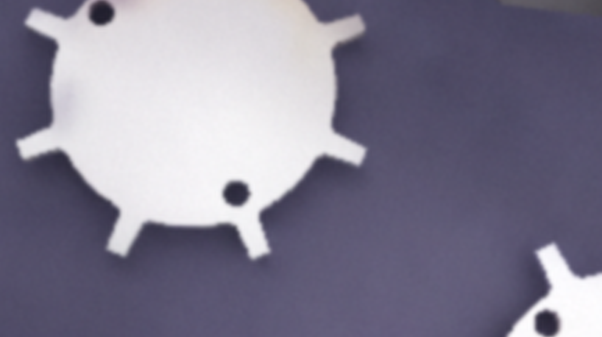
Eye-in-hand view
**How far back from the lens is the toothed plate seen at (252, 121) in inches? Just the number.**
6.1

**Find the real distance, not the image one, between the toothed plate seen at (252, 121) and point (143, 193). In inches, please. Just the number.**
0.6

**Point (268, 226) is how far from the camera in inches? Just the number.**
6.1

**How much distance separates the camera from point (441, 171) in inches? Just the number.**
6.2

**How far away does point (143, 193) sit from the point where this was shot in inches? Just the number.**
6.0

**i need the depth for point (444, 54)
In inches, please. Just the number.**
6.3

